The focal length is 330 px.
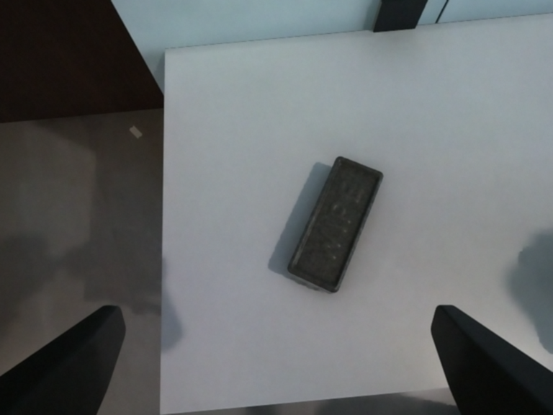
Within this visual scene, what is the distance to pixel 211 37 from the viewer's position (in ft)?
1.342

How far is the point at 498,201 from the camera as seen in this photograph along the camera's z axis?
1.121ft

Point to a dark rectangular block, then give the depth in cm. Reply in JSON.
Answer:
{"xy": [320, 264], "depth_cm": 29.8}

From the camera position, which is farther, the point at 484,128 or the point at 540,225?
the point at 484,128

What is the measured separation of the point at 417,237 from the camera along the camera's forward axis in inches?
13.10

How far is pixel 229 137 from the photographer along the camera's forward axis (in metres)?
0.373

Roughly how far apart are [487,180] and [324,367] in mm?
255

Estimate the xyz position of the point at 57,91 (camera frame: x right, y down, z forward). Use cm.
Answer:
(-75.3, -39.9, 113.6)

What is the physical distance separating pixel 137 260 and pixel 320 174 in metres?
0.927

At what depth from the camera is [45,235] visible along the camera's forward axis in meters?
1.136

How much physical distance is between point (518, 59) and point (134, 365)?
1148 millimetres

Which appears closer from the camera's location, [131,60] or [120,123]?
[131,60]

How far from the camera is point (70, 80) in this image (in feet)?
3.587

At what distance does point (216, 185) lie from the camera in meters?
0.356

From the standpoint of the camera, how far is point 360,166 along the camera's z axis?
12.71 inches

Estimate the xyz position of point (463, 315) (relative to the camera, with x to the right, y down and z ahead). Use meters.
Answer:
(0.048, 0.027, 0.084)

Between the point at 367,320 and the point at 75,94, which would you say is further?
the point at 75,94

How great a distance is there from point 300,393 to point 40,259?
45.42 inches
